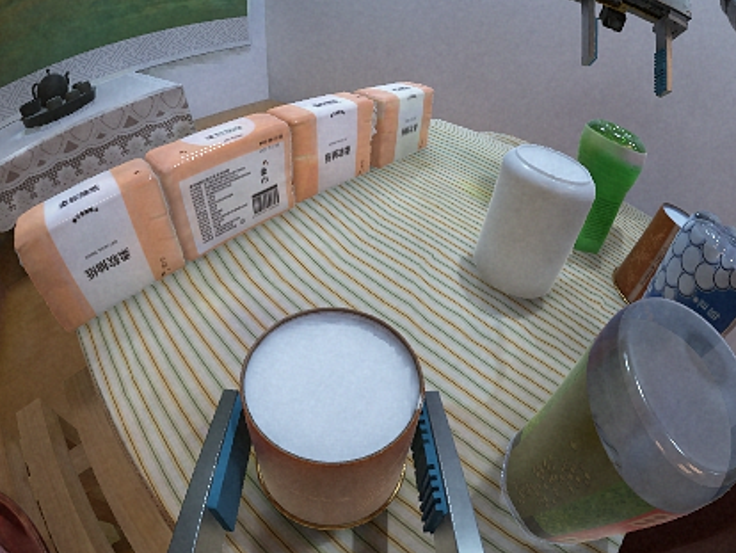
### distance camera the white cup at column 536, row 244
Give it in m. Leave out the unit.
0.215

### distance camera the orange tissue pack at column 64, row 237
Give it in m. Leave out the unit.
0.155

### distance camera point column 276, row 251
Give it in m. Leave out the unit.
0.268

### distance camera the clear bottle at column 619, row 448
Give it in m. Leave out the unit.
0.075

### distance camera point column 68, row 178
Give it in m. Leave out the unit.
0.592

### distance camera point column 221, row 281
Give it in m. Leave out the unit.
0.239

